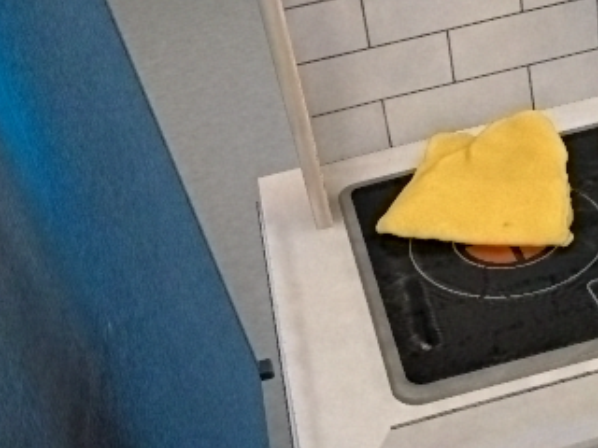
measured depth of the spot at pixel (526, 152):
58.5 centimetres
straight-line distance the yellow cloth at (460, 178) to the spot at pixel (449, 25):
10.8 centimetres
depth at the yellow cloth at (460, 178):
57.9 centimetres
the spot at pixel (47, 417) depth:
62.0 centimetres
